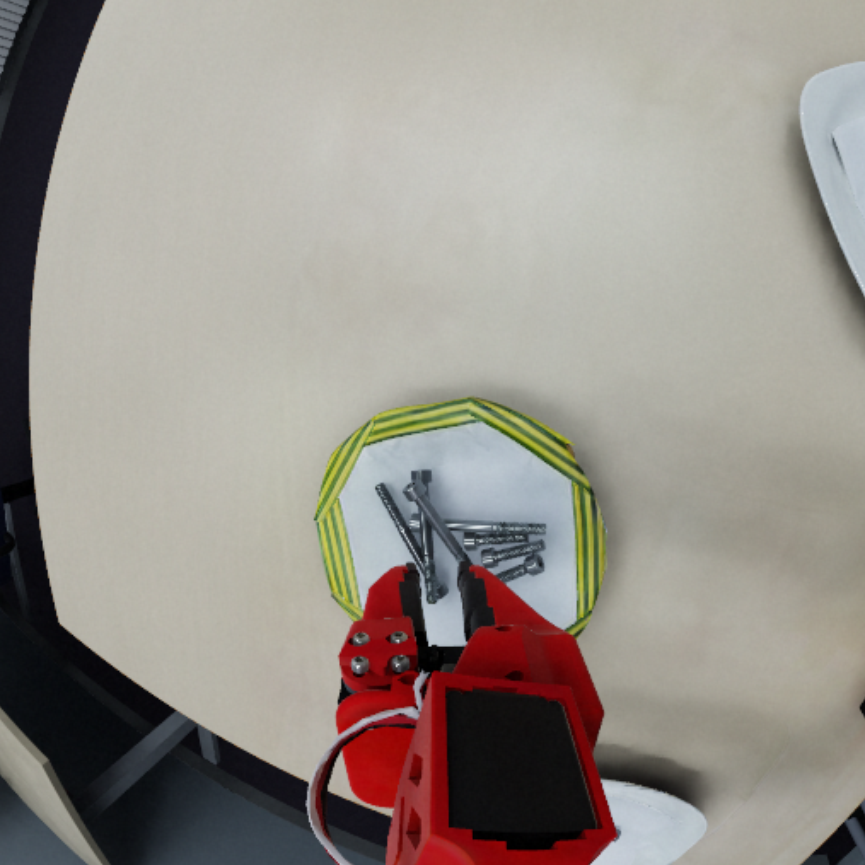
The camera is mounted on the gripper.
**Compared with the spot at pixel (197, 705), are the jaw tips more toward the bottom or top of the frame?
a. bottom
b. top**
b. top

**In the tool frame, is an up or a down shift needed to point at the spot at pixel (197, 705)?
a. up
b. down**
b. down

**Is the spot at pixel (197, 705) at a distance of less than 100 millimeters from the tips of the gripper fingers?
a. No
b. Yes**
a. No

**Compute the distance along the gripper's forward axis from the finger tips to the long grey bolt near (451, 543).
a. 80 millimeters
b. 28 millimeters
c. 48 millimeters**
b. 28 millimeters

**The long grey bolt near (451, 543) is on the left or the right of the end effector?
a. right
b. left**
a. right

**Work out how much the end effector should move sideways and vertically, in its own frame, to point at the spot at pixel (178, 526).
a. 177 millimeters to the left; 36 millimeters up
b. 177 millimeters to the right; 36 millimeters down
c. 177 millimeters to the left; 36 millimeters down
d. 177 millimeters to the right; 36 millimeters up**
c. 177 millimeters to the left; 36 millimeters down

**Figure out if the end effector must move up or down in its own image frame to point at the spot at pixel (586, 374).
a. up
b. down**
a. up

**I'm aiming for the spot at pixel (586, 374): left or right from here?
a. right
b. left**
a. right

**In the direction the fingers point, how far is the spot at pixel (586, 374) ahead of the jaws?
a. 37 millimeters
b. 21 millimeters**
a. 37 millimeters

